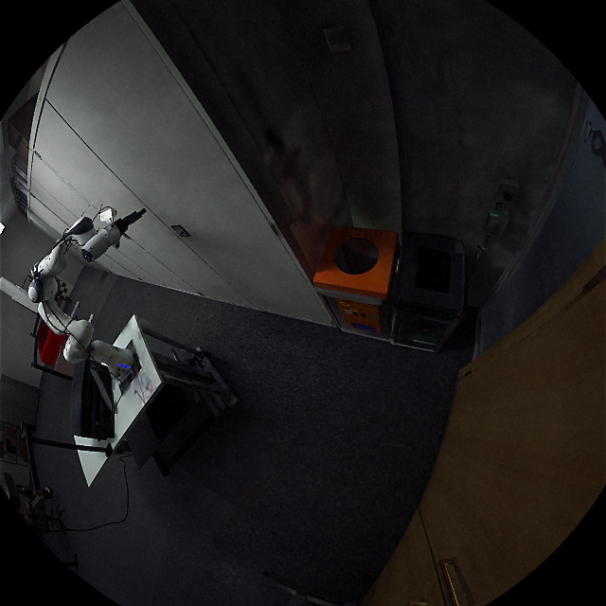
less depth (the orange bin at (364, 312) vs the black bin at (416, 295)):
the black bin
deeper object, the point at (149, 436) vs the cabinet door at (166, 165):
the point at (149, 436)
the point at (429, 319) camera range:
0.952 meters
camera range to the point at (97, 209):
1.085 meters
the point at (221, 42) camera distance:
0.346 meters
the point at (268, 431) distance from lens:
1.477 meters
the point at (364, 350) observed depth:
1.520 meters
